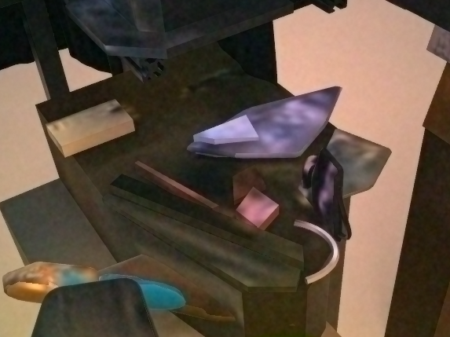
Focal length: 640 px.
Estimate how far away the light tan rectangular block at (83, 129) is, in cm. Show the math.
Real span ≈ 9.2 cm
Edges: (53, 141), (127, 113)
Span in pixels = √((127 - 53)² + (141 - 113)²) = 79 px
Depth = focal length · real span / span in pixels = 640 · 9.2 / 79 = 74.5 cm
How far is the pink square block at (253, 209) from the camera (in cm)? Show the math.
Real span ≈ 3.6 cm
Edges: (242, 201), (271, 221)
Span in pixels = √((271 - 242)² + (221 - 201)²) = 35 px
Depth = focal length · real span / span in pixels = 640 · 3.6 / 35 = 65.8 cm
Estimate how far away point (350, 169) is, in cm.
64.9
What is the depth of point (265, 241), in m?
0.590
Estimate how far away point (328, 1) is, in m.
0.540
